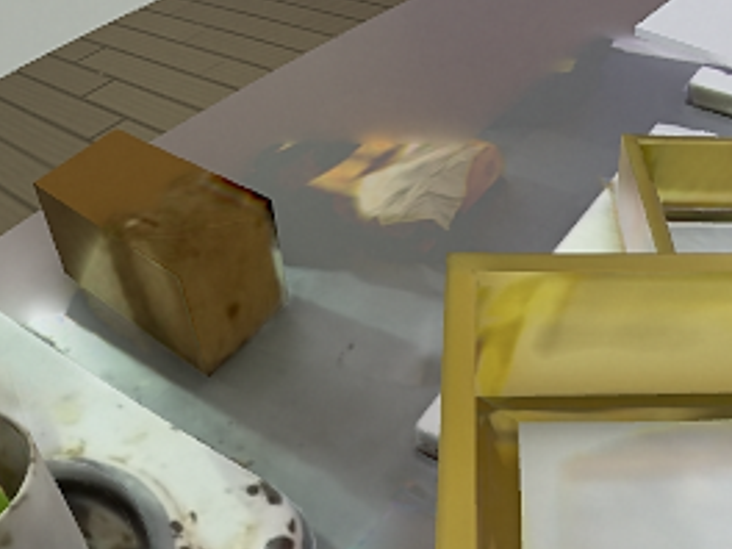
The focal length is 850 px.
**Question:** Could you figure out which of the spot at column 666, row 170 and the dark round ring located at column 126, row 497 is farther away?
**Answer:** the spot at column 666, row 170

**Question:** For this image, determine the depth of the brown rectangular block located at column 162, row 231. Measure in inches. A rough figure will do.
**Answer:** roughly 20 inches

**Question:** depth check: the spot at column 511, row 239 beyond the spot at column 564, row 45?
**Answer:** nope

**Question:** What is the direct line distance between the brown rectangular block located at column 162, row 231 and the dark round ring located at column 126, row 497 (inches)? A rough figure will do.
**Answer:** roughly 6 inches

**Question:** Is the spot at column 98, row 289 in excess of 50 inches from the lens?
**Answer:** nope

**Question:** What's the range from the camera to the spot at column 223, row 367 (inches)? A rough figure will do.
**Answer:** roughly 20 inches

**Question:** Report the depth value at the spot at column 103, row 350. Measure in inches. A rough figure will do.
**Answer:** roughly 21 inches

**Question:** Tell me the distance from the viewpoint to the spot at column 203, row 140. Measure in inches. A rough figure will do.
**Answer:** roughly 29 inches

